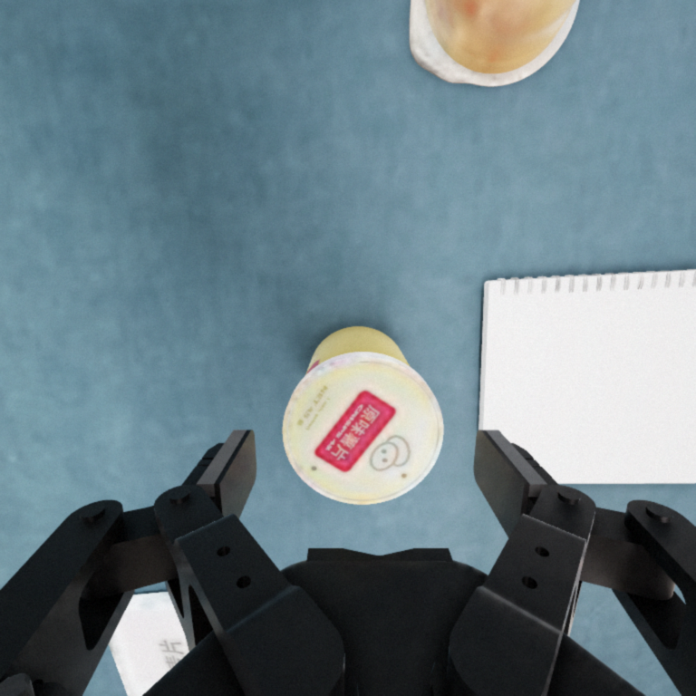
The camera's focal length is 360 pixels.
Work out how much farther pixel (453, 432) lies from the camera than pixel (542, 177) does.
by 3.9 centimeters
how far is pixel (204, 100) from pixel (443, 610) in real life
It comes to 25.5 centimeters.
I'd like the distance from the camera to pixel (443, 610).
The depth is 6.4 centimeters.
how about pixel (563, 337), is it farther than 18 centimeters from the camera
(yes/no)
yes
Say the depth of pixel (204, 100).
The camera is 20.4 centimeters from pixel (204, 100).
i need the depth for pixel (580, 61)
Maybe 19.9 centimeters.
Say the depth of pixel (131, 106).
20.5 centimeters or so.
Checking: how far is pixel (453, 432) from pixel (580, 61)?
Roughly 23.3 centimeters in a straight line.
